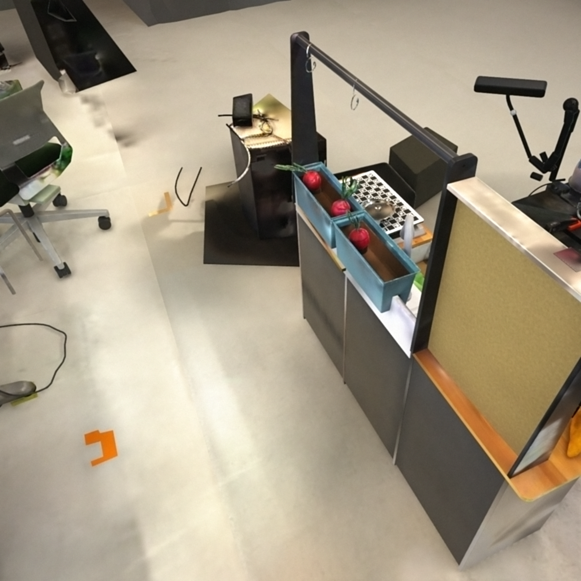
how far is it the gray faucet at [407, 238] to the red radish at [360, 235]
0.12 metres

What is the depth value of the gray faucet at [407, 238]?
1.21 metres

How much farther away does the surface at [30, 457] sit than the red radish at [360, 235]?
0.44 metres

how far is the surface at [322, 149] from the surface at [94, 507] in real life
1.55 metres

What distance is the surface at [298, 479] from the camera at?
1.61 metres

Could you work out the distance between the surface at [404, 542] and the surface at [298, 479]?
0.35 metres

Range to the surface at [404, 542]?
1.46 metres

